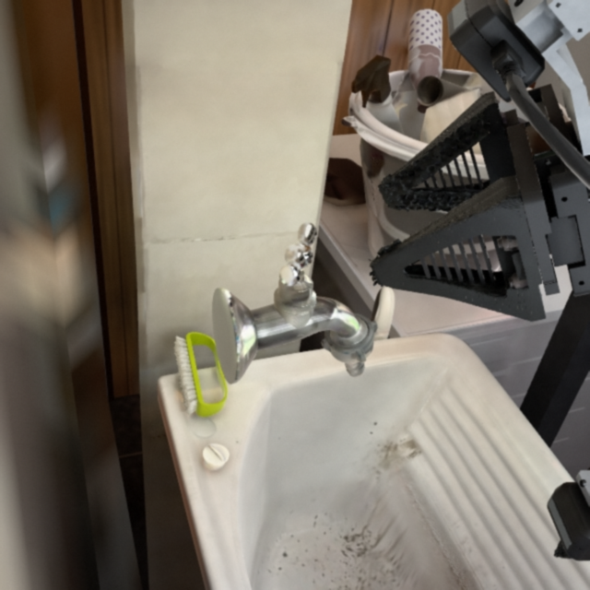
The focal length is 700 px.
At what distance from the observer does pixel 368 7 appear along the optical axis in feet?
4.831

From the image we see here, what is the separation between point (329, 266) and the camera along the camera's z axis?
1.131m

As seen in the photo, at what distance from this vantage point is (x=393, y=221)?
98.5 centimetres

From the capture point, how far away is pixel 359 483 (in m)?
0.899

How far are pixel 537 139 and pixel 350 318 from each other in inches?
6.06

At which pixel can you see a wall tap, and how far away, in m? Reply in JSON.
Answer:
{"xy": [281, 323], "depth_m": 0.399}

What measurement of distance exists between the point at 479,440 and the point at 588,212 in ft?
1.683

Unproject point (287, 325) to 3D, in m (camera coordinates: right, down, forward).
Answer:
(-0.004, 0.018, 0.399)

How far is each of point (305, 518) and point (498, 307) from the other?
2.133 feet

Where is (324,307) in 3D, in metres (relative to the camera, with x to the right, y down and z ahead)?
(0.017, 0.007, 0.407)

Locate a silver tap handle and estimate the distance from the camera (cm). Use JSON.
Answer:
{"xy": [289, 276], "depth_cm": 36.3}

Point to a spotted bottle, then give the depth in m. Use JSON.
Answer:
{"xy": [430, 35], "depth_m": 1.063}

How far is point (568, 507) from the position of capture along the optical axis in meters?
0.407

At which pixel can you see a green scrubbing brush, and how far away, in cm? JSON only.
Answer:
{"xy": [194, 403], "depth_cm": 71.7}

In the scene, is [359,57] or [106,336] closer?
[359,57]

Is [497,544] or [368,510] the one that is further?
[368,510]

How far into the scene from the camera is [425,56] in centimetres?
104.3

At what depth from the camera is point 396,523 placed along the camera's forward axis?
0.856m

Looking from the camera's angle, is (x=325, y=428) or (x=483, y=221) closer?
(x=483, y=221)

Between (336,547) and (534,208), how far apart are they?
28.09 inches

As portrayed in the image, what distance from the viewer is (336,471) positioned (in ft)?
2.903
